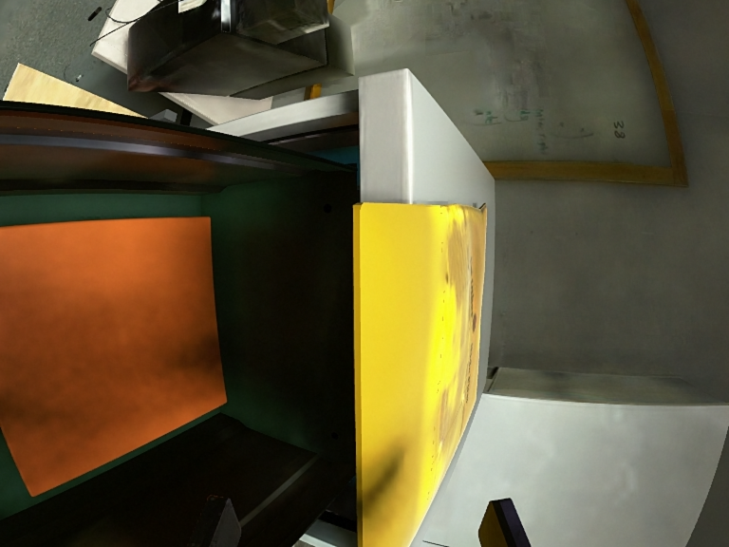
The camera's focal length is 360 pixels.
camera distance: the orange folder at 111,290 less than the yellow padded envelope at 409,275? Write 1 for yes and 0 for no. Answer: 0
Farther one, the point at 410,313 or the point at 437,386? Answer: point at 437,386
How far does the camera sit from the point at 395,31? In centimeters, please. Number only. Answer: 109
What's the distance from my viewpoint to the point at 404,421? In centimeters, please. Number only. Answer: 14
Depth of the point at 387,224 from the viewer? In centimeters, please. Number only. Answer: 11
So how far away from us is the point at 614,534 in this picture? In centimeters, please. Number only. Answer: 46
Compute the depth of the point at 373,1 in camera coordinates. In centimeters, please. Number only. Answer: 114
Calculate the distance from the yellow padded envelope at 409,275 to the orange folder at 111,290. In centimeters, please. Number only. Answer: 29
